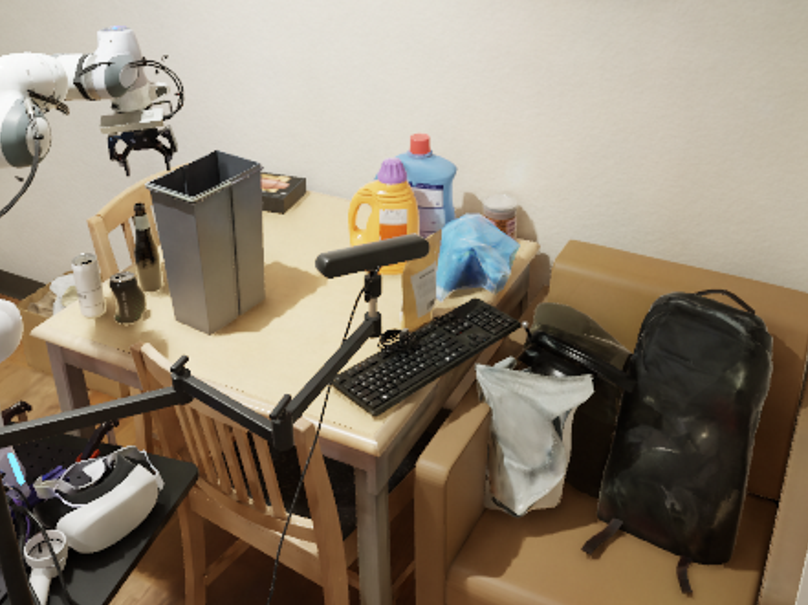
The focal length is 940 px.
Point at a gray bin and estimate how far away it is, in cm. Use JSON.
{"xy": [204, 230], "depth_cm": 199.5}
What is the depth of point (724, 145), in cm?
218.0
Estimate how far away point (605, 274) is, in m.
2.217
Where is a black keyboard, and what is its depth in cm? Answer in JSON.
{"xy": [389, 369], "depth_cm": 194.8}
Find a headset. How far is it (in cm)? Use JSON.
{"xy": [85, 523], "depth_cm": 152.6}
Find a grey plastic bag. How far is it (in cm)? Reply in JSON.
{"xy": [526, 464], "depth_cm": 201.1}
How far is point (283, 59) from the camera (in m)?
2.667
